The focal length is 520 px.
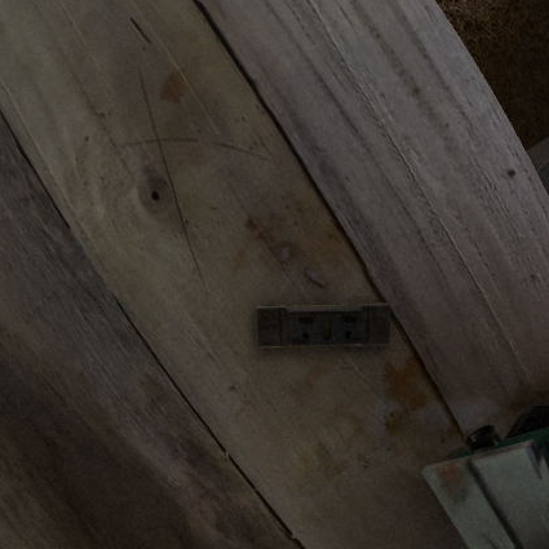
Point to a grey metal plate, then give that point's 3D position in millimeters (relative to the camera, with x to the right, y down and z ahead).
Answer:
(314, 324), at (25, 31, 319)

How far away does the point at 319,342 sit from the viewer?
0.321 metres

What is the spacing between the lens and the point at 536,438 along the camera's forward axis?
234 mm

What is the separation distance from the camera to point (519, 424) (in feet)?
0.949

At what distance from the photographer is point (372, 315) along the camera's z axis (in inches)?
12.47

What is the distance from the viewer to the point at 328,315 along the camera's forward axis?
31.8 cm

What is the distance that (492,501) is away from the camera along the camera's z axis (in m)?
0.242
